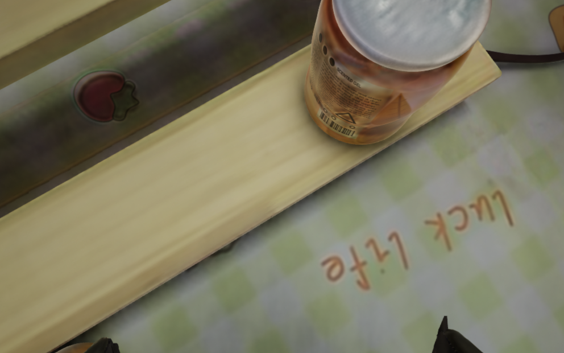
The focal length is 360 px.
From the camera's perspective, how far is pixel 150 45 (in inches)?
10.58

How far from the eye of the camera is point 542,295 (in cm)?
24.0

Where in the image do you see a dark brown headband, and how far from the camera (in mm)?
[522, 58], 257 mm

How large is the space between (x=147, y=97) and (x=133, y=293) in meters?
0.139

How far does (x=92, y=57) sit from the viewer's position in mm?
266

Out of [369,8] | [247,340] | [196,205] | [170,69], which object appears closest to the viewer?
[369,8]

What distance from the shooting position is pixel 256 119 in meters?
0.213

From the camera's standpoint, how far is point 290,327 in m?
0.235

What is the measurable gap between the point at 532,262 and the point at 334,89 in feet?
0.645

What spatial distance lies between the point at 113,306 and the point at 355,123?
6.31 inches

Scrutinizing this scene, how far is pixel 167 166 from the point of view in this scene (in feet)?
0.680

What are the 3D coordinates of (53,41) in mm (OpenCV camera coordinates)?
(-83, -49, 131)

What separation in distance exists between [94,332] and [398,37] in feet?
0.802

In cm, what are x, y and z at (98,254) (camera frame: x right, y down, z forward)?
(-10.1, 4.3, 19.8)

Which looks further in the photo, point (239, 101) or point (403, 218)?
point (403, 218)

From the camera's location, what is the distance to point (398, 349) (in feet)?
0.765

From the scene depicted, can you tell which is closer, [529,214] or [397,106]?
[397,106]

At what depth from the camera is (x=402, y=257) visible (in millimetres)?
244
